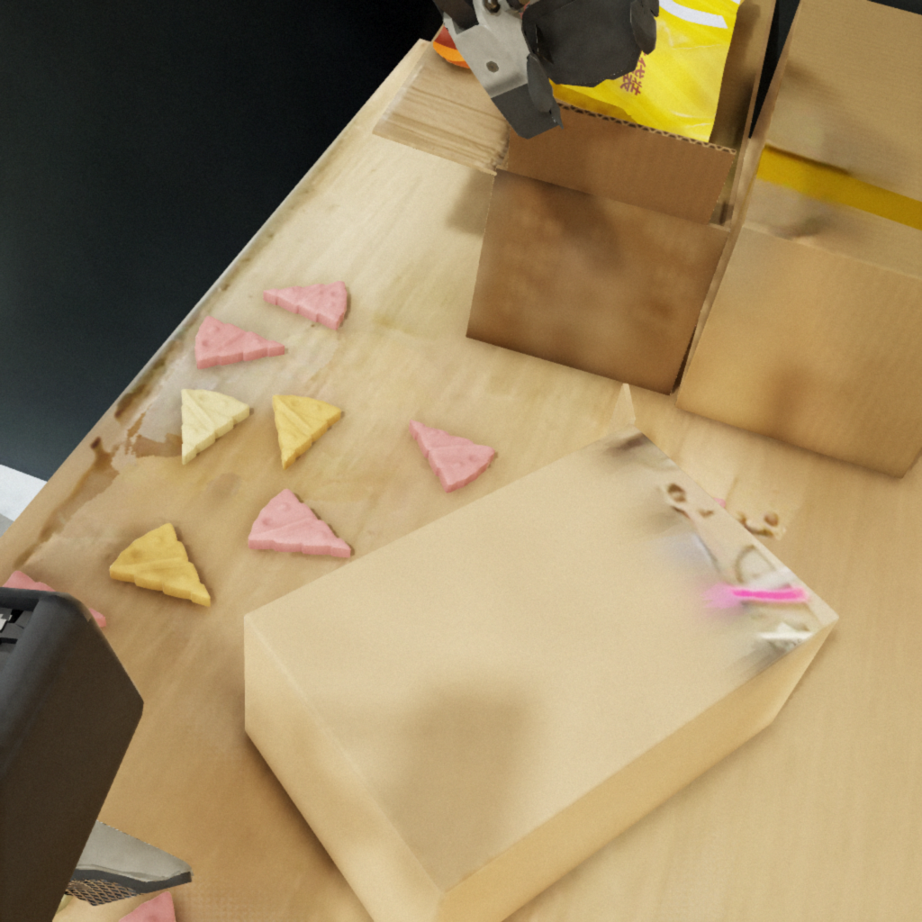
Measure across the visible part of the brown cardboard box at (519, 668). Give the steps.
Real span ≈ 21.9 cm
Endpoints: (303, 815), (737, 521)
Apparent span = √((737 − 303)² + (815 − 521)²) = 524 px
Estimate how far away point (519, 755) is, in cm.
41.0
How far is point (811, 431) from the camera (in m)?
0.66
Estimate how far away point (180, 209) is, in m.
1.15
